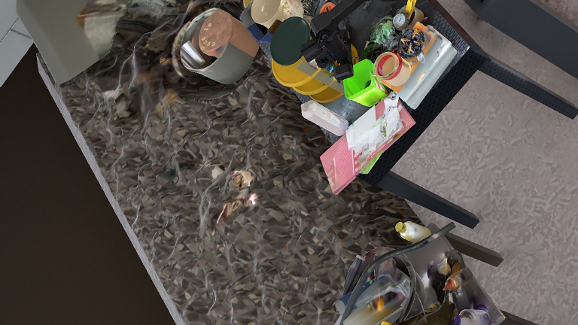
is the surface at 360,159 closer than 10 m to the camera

Yes

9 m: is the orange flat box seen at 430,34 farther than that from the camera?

No

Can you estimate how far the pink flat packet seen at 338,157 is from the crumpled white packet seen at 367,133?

Roughly 0.15 m

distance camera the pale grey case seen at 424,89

Roughly 4.43 m

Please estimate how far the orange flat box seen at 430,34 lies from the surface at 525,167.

Roughly 0.85 m

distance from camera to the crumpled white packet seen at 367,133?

Roughly 4.56 m

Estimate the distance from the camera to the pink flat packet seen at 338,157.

Roughly 4.63 m

